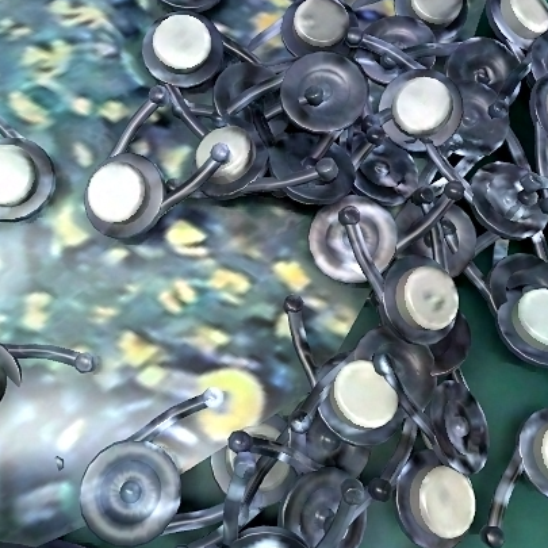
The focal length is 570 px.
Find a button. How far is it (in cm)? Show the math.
Pixel: (366, 403)
Edge pixels: (334, 377), (385, 441)
Apparent size = √((385 − 334)² + (441 − 377)²) = 82 px
Physical size ≈ 1.4 cm
Depth = focal length × physical size / apparent size = 570 × 1.4 / 82 = 9.7 cm
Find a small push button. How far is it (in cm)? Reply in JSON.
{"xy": [114, 209], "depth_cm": 10.5}
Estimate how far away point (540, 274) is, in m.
0.113
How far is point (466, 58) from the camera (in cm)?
12.0
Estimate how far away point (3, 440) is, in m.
0.099
